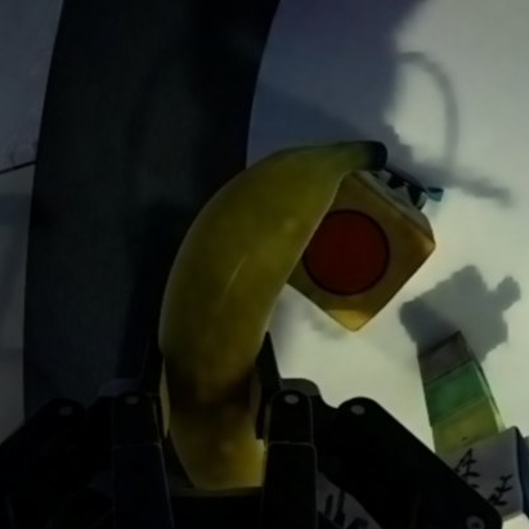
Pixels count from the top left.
What lateral offset separates the green block at (x=448, y=395) from the gripper's fingertips, in meters? -> 0.212 m right
How far is the green block at (x=448, y=395) in front of your fingers, counting only the direction they point, in meters? -> approx. 0.121 m
gap between jaw tips and the grey block at (x=445, y=361), in meters? -> approx. 0.313 m
